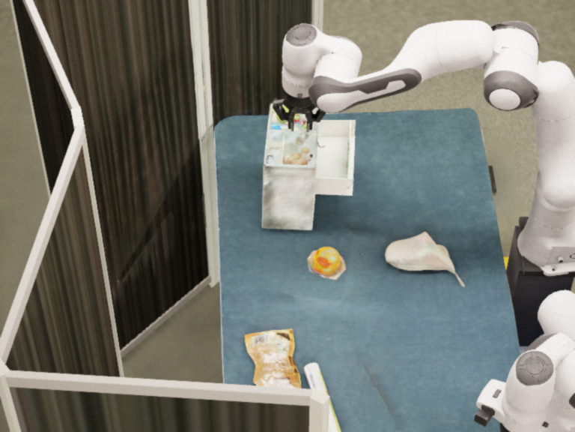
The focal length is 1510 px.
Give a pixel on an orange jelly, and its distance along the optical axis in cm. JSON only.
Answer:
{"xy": [326, 260], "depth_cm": 371.8}

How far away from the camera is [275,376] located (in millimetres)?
3543

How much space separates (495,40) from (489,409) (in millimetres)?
841

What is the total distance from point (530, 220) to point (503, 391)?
34.16 inches

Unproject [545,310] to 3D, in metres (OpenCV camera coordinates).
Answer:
(0.551, 0.201, 3.228)

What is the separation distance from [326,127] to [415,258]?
1.310 feet

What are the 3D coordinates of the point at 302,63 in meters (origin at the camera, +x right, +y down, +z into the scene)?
(0.033, -0.343, 3.400)

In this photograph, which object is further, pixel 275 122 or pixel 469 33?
pixel 275 122

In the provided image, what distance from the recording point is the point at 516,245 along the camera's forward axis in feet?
12.466

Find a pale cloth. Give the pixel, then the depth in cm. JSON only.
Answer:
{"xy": [415, 253], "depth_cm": 373.5}

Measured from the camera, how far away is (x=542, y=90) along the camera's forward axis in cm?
328.9

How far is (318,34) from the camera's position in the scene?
3.382m

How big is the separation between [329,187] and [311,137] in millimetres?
131

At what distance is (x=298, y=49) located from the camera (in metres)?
3.369

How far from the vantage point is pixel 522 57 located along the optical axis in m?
3.262

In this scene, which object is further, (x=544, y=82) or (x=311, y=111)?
(x=311, y=111)

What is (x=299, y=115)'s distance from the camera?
3756mm

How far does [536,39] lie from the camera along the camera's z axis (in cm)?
332.5
